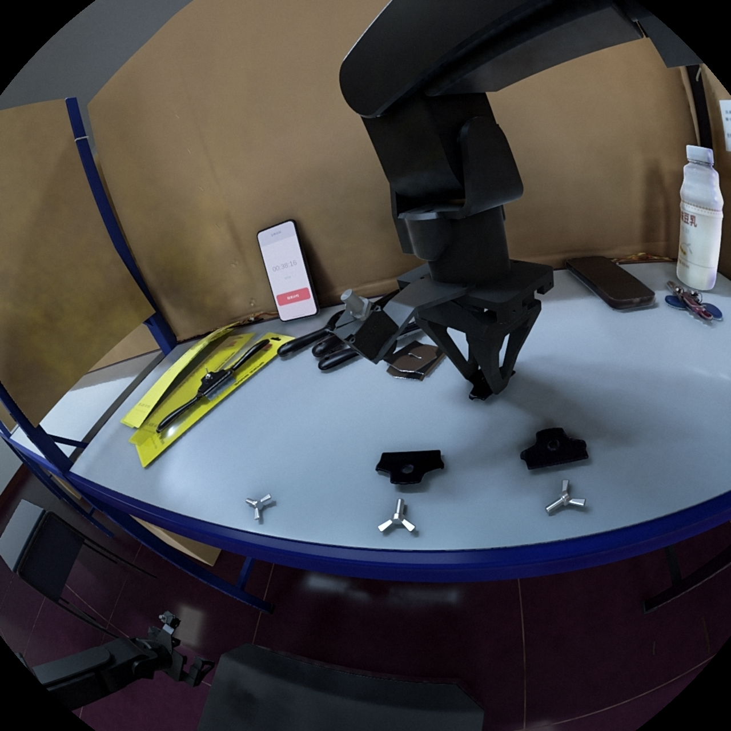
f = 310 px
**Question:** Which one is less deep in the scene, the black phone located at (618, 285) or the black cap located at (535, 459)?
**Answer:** Looking at the black phone located at (618, 285) and the black cap located at (535, 459), what sits nearer the lens is the black cap.

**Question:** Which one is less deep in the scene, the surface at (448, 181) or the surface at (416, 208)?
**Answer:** Looking at the surface at (448, 181) and the surface at (416, 208), what sits nearer the lens is the surface at (448, 181).

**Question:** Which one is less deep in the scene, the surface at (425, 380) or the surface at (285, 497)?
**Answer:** Looking at the surface at (425, 380) and the surface at (285, 497), what sits nearer the lens is the surface at (285, 497).

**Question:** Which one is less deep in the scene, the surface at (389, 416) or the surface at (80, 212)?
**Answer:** Looking at the surface at (389, 416) and the surface at (80, 212), what sits nearer the lens is the surface at (389, 416).

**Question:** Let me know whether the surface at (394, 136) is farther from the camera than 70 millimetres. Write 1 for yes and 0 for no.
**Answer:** 1

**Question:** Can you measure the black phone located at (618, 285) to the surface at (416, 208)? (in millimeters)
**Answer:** A string stretched from the black phone located at (618, 285) to the surface at (416, 208) would measure 297 millimetres.

